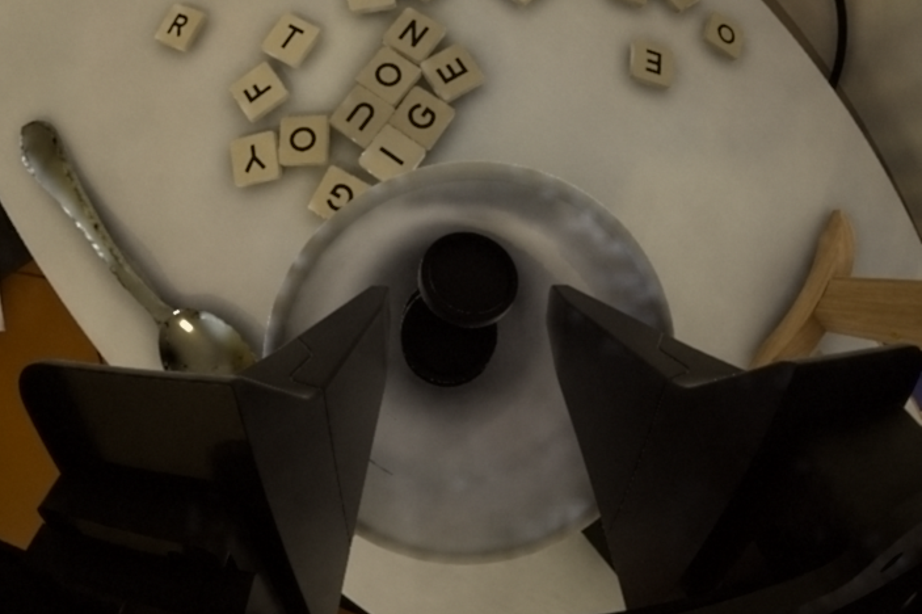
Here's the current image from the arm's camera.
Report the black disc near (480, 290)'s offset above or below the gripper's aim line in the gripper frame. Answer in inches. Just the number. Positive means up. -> -0.6
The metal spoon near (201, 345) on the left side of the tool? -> Yep
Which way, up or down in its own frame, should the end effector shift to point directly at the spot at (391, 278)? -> down
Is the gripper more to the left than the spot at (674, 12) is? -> Yep
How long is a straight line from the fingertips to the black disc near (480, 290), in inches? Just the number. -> 1.7
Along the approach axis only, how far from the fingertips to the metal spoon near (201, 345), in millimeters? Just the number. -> 56
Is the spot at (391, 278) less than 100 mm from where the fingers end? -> Yep
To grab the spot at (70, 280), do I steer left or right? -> left
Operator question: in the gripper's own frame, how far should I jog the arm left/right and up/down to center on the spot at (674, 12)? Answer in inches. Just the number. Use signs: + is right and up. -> [4.2, 3.4]
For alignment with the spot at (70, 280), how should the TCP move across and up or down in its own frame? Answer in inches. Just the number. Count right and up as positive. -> [-6.9, -1.1]
